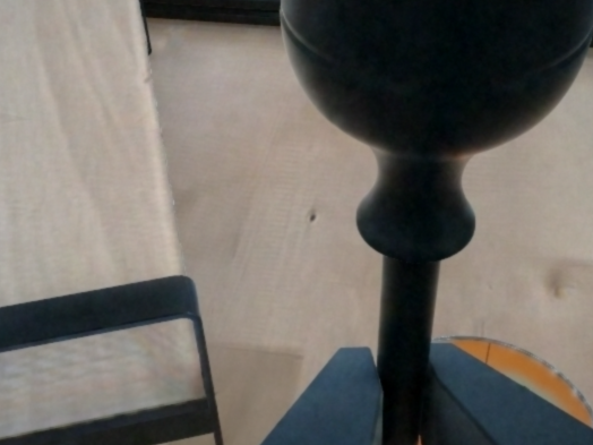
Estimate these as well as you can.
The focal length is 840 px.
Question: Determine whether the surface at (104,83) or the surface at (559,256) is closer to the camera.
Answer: surface at (104,83)

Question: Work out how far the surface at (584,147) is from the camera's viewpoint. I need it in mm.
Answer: 488

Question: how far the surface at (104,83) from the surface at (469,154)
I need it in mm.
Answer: 242

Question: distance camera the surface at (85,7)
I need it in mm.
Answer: 327

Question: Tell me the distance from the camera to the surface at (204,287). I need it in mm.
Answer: 419

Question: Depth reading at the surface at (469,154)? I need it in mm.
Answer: 63

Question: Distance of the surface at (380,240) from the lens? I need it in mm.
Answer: 77

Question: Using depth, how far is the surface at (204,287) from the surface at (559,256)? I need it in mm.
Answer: 180

